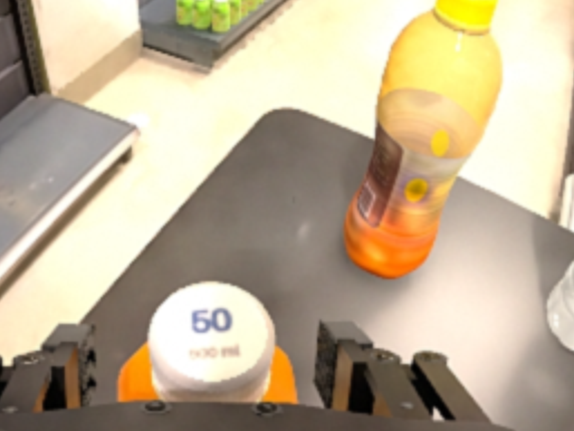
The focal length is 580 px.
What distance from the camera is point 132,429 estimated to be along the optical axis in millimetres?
72

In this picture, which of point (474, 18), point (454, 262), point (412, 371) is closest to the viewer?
point (412, 371)

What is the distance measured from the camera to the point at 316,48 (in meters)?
2.02

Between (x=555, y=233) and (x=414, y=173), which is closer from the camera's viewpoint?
(x=414, y=173)

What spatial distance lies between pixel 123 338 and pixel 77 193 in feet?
3.28

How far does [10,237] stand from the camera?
3.755 feet

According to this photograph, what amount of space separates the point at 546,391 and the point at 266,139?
311mm

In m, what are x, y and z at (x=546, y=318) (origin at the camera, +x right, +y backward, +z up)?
(0.203, -0.414, -0.075)

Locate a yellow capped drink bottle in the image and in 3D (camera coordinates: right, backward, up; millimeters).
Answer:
(425, 103), at (75, -299, 59)

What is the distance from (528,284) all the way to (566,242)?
73mm

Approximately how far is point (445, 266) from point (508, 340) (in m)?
0.07

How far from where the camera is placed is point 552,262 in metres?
0.45

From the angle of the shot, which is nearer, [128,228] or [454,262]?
[454,262]

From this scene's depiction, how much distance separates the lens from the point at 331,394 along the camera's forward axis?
12.4cm

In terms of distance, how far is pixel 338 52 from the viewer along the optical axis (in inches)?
79.52

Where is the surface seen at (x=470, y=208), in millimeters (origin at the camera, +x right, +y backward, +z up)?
(158, -482, 7)

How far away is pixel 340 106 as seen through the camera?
180.1 centimetres

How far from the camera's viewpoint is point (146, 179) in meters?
1.49
